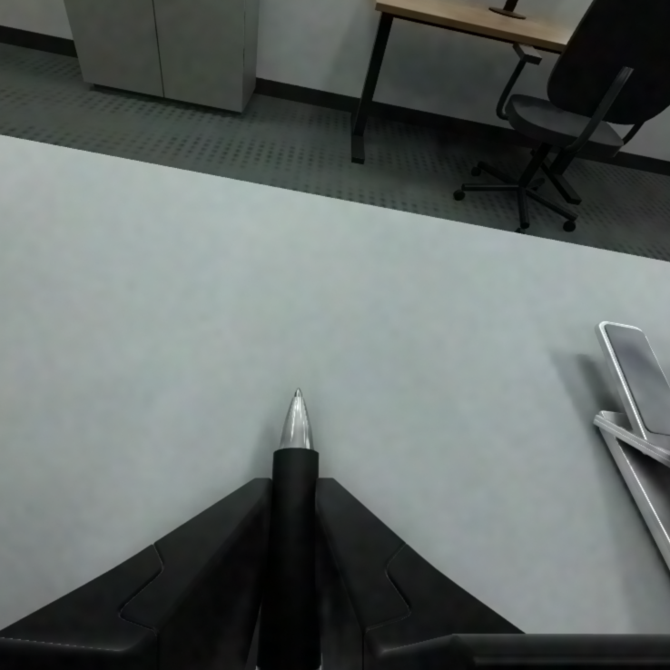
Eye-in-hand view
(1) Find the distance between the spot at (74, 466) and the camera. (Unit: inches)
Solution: 3.9 in
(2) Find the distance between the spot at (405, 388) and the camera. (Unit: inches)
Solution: 5.3 in
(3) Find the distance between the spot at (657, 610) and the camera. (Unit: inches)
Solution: 4.4 in
